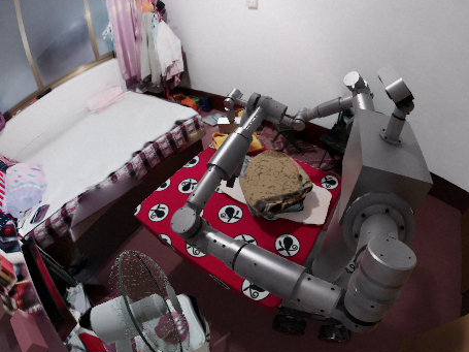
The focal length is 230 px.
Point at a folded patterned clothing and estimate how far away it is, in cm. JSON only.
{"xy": [265, 174], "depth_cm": 107.8}
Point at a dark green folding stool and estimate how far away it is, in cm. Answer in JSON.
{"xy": [277, 127], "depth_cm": 205.9}
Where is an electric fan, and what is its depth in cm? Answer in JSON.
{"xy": [160, 322], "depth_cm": 47.1}
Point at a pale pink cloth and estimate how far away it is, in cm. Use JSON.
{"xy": [313, 212], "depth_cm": 104.4}
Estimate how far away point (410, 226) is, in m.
0.409
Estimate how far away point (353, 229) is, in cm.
46.6
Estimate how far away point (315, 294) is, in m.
0.324
